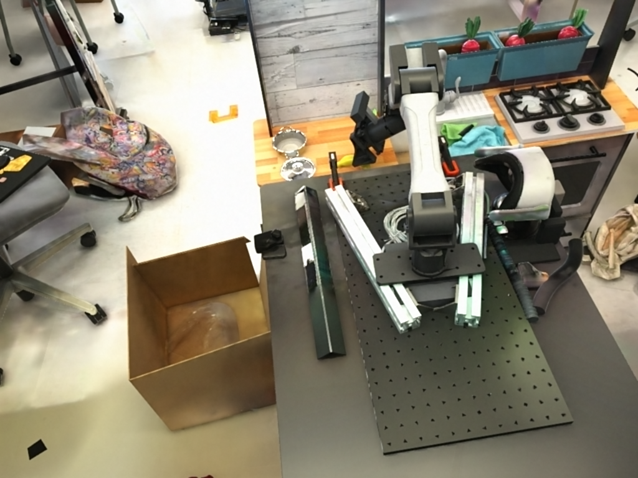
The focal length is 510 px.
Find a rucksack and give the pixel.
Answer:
(141, 148)

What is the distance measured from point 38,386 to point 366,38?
152.3cm

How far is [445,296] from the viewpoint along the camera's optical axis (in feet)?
3.051

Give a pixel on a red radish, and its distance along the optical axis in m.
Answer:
[473,32], 1.472 m

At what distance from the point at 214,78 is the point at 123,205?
0.967 m

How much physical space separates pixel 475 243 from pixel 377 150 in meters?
0.440

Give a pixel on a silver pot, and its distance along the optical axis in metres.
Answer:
[294,140], 1.520 metres

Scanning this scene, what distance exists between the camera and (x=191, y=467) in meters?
1.510

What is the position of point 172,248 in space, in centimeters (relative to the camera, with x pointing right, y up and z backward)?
(-58.4, -3.6, -205.5)

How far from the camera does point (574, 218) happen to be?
5.672 ft

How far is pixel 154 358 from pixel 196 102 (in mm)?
1546

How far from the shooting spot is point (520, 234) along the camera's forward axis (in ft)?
3.438

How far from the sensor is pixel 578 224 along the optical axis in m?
1.761

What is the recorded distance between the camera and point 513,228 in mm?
1038

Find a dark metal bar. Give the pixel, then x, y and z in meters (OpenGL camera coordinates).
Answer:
(309, 202), at (-0.021, 0.081, -1.139)

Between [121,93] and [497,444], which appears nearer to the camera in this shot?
[497,444]

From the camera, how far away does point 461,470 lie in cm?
78.4

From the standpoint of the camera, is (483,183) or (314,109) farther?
(314,109)

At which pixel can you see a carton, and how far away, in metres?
(198,370), 1.362 metres

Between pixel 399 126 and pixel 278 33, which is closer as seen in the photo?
pixel 399 126

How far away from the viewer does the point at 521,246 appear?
1028 mm

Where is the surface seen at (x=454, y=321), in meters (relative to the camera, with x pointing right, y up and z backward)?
(0.246, -0.150, -0.932)

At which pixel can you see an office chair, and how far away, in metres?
[36,209], 1.558 metres
